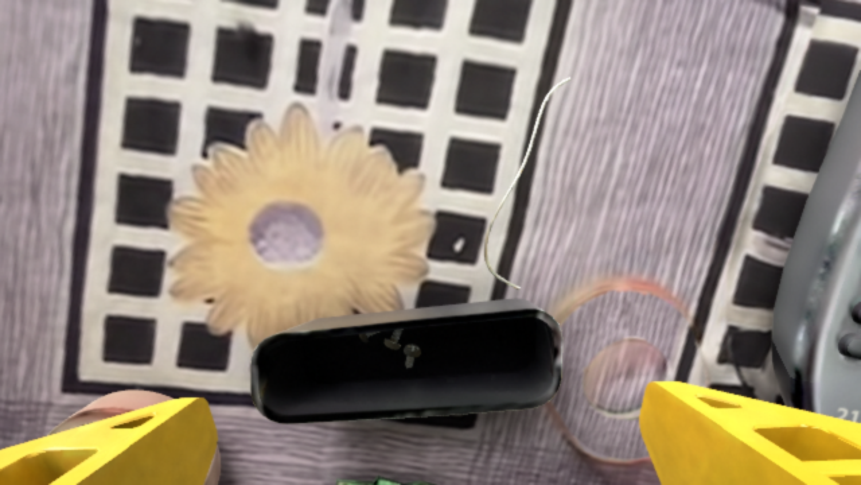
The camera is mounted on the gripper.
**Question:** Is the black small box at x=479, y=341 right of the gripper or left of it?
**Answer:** Right

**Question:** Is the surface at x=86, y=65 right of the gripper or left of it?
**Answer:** Left

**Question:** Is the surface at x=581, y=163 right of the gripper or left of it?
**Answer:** Right

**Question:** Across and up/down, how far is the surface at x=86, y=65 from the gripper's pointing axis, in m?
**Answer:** Left 0.090 m / up 0.067 m

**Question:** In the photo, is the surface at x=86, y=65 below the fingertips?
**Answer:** No

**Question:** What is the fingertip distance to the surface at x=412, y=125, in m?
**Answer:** 0.073 m

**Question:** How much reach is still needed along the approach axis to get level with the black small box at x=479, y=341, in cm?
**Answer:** 3.3 cm

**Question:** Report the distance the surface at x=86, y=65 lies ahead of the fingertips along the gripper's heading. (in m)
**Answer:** 0.056 m

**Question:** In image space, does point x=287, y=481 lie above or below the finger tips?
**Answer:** Below

